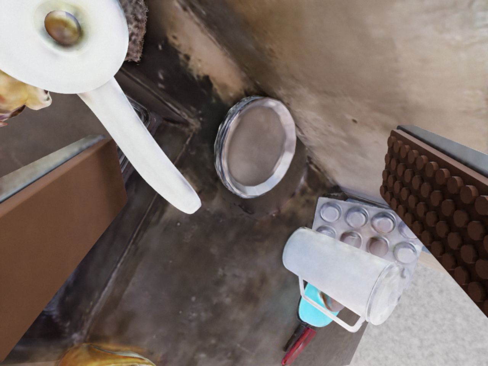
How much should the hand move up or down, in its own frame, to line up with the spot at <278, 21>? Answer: up 0.061 metres
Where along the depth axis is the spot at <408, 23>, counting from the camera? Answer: approximately 0.314 metres
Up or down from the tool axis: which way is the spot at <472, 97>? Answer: down
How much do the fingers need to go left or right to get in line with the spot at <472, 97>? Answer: right 0.263 metres
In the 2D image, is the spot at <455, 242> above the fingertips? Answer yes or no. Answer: no
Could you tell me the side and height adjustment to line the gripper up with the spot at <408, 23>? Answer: right 0.161 metres; up 0.053 metres
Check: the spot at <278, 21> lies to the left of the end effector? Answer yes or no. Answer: no
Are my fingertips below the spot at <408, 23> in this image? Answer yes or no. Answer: yes
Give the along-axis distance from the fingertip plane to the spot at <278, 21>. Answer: approximately 0.367 metres
